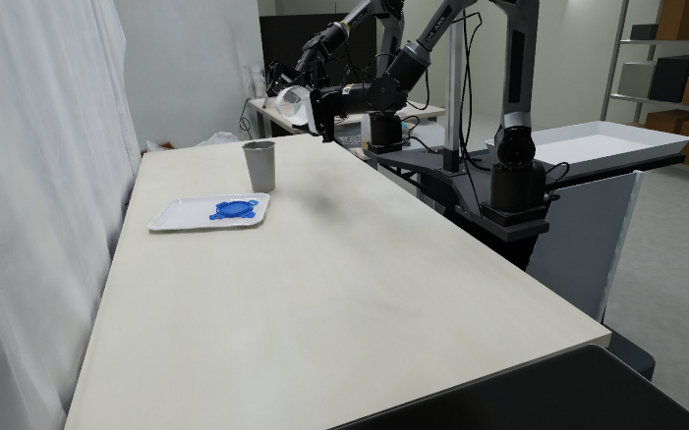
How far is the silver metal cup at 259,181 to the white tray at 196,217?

~19.7 cm

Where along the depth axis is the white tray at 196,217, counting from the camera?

The camera is 100.3 cm from the white tray at 196,217.

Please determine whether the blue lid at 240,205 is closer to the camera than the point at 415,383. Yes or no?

No

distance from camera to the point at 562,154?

That's 123.7 cm.

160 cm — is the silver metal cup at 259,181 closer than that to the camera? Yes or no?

Yes

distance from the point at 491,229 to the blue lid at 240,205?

approx 58.6 cm

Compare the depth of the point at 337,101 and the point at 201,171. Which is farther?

I'd go with the point at 201,171.

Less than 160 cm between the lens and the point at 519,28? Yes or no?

Yes

